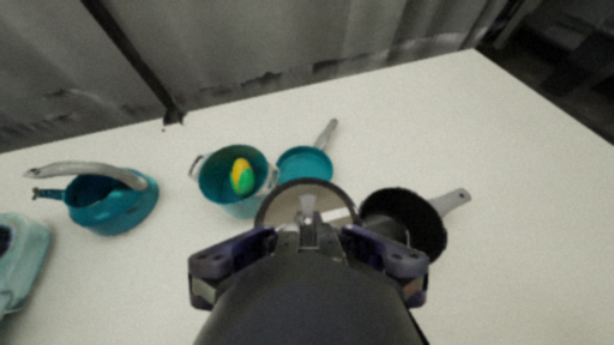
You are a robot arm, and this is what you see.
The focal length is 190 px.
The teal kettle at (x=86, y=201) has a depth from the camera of 14.1 inches.
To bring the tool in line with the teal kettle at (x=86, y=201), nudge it left.
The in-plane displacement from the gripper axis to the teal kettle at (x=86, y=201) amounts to 16.0 inches left and 0.8 inches down.
